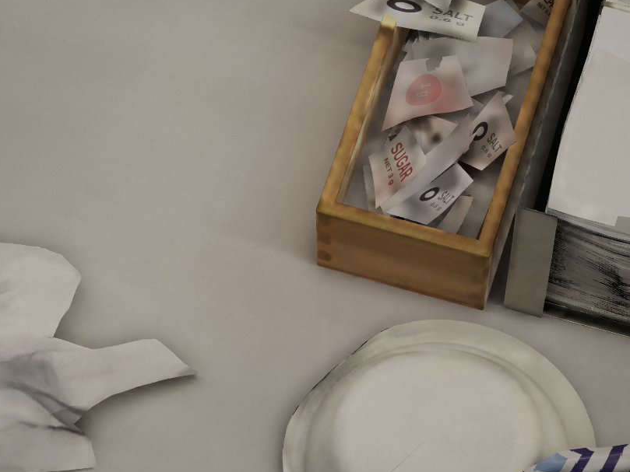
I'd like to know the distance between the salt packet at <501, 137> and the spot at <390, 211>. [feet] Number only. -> 0.2
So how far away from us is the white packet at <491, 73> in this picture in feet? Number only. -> 4.5
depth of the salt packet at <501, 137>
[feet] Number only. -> 4.5
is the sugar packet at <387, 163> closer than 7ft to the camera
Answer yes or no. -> Yes
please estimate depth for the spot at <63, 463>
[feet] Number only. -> 4.4
